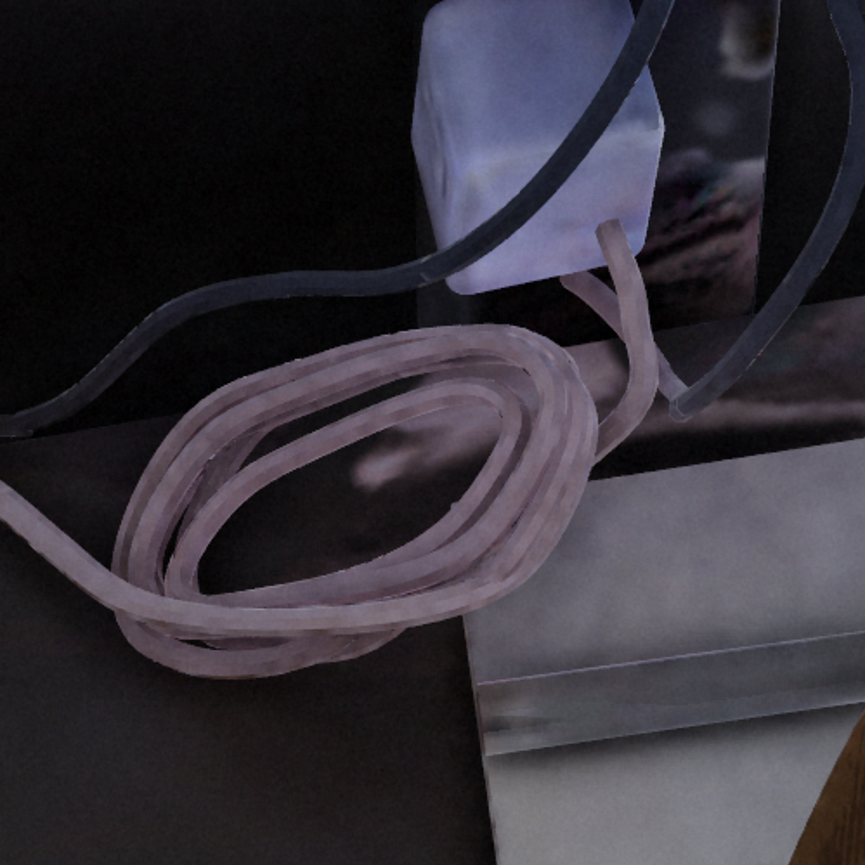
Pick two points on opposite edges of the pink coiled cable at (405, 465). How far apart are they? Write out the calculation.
Actual size ≈ 8.6 cm
Opposite edges: (76, 585), (658, 374)
Size in the image = √((658 - 76)² + (585 - 374)²) = 619 px
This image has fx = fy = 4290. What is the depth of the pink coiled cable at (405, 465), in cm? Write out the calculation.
Depth = focal length · actual size / size in the image = 4290 · 8.6 / 619 = 59.6 cm
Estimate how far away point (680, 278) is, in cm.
67.4
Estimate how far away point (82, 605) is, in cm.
61.9
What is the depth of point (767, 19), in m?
0.631
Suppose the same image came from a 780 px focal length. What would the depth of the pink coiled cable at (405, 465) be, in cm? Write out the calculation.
Depth = focal length · actual size / size in the image = 780 · 8.6 / 619 = 10.8 cm
